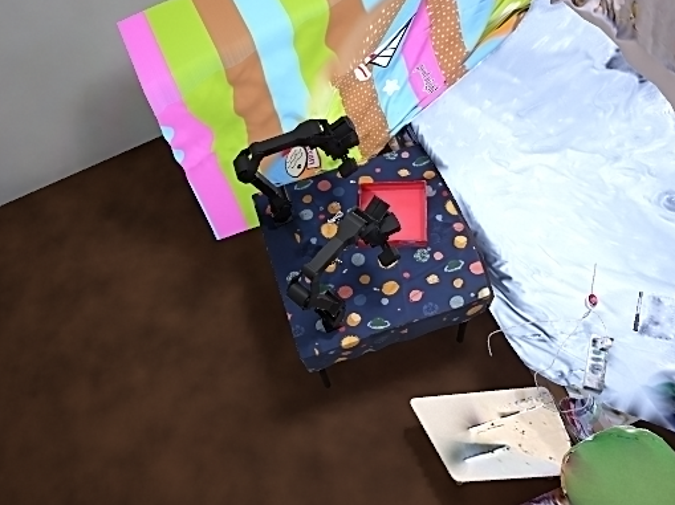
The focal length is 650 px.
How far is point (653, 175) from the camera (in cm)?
210.8
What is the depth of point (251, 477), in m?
2.54
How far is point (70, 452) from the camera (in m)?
2.73
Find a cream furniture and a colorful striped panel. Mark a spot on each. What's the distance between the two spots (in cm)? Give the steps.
Cream furniture: pixel (500, 439), depth ≈ 219.4 cm
Colorful striped panel: pixel (236, 81), depth ≈ 221.3 cm
Difference in the image plane ≈ 150.3 cm
Depth difference = 221.3 - 219.4 = 1.9 cm
Straight-line distance = sqrt(difference in the image plane^2 + depth difference^2) = sqrt(150.3^2 + 1.9^2) = 150.3 cm
